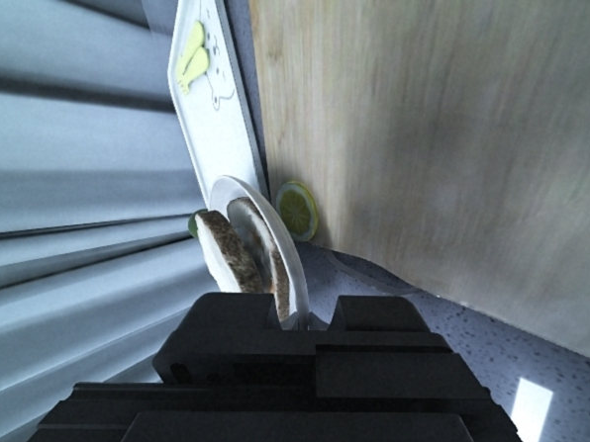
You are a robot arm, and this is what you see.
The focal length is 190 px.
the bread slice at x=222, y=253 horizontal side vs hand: Left.
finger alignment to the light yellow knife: 13 cm left and 24 cm up.
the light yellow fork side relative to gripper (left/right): Left.
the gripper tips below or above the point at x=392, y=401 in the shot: Above.
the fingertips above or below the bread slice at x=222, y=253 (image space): Below.
